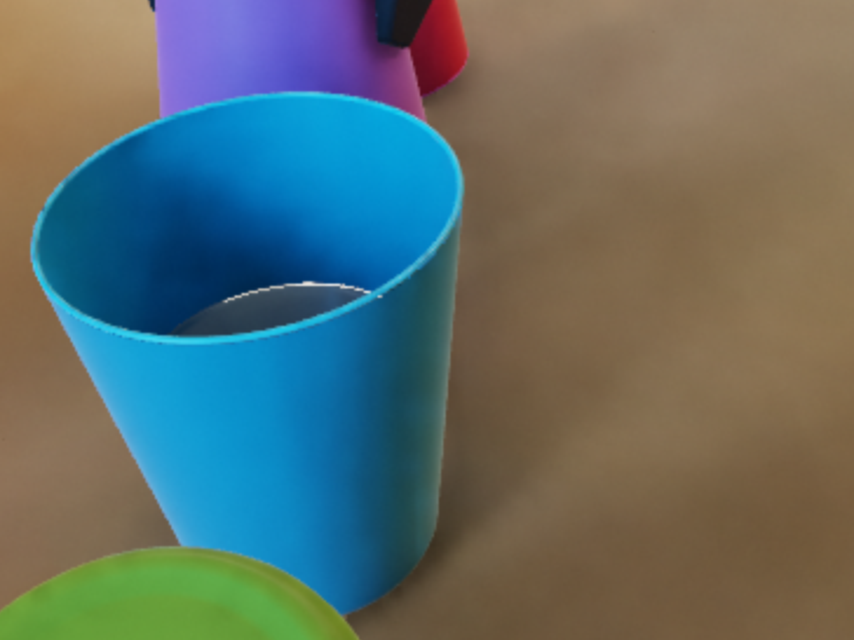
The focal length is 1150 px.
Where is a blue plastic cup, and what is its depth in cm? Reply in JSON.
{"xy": [287, 437], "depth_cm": 19.0}
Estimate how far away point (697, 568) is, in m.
0.227
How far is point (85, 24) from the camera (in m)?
0.507
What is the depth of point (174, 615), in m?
0.133
